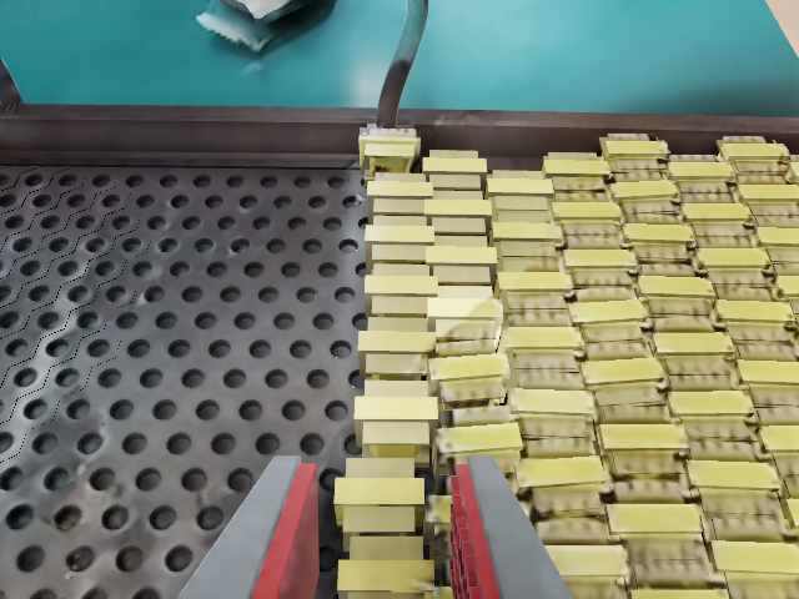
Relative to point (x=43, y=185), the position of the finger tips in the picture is lower.
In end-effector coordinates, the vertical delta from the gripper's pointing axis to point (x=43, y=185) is 5.9 centimeters up.
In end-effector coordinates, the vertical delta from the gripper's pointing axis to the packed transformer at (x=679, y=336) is 2.4 centimeters up.
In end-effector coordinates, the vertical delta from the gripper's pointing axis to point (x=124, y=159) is 6.7 centimeters up.
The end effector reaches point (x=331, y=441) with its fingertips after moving 1.3 centimeters to the left, 0.1 centimeters up and 3.9 centimeters forward.
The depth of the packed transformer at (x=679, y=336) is 16.6 centimeters.
